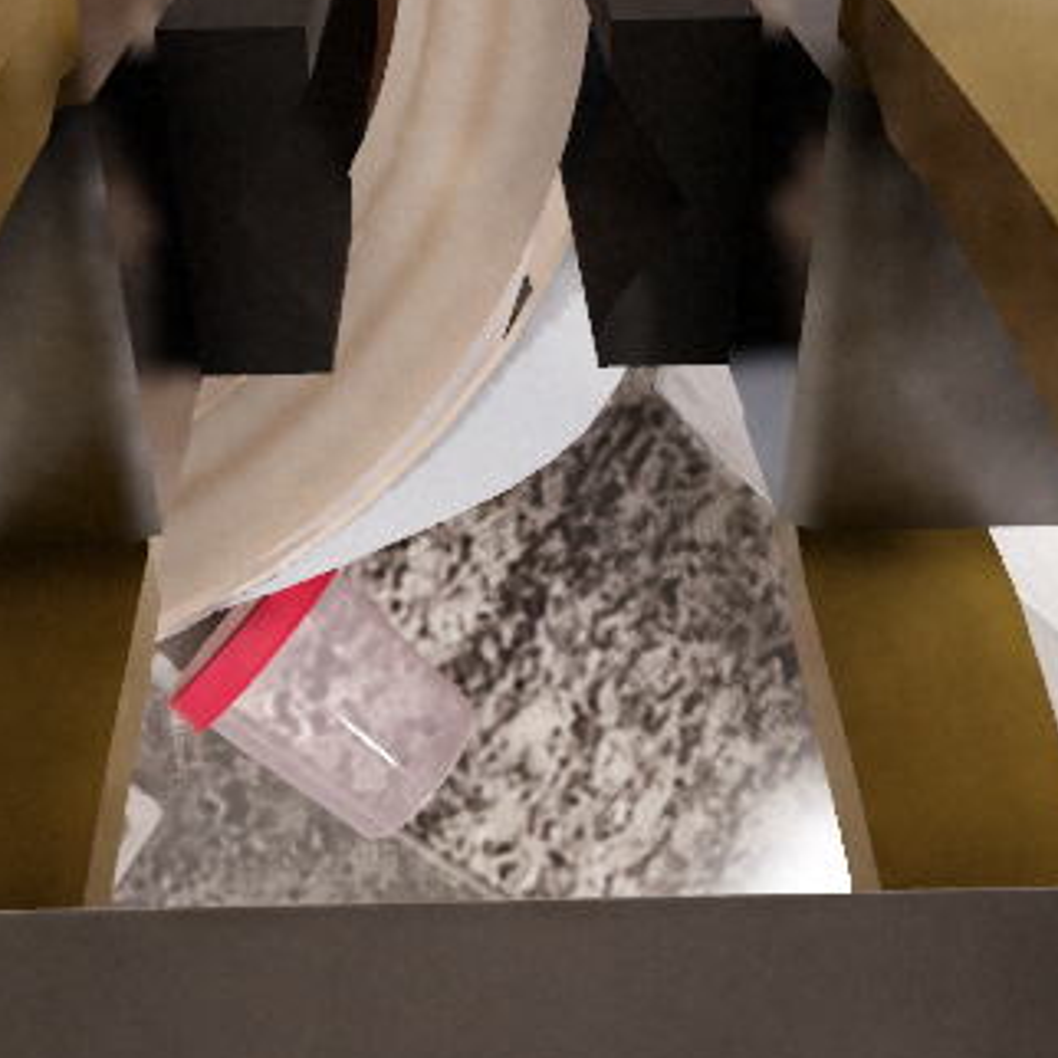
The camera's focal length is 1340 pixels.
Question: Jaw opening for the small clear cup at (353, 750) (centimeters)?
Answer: 4.9

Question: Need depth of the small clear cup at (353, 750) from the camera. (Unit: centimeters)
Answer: 30.5

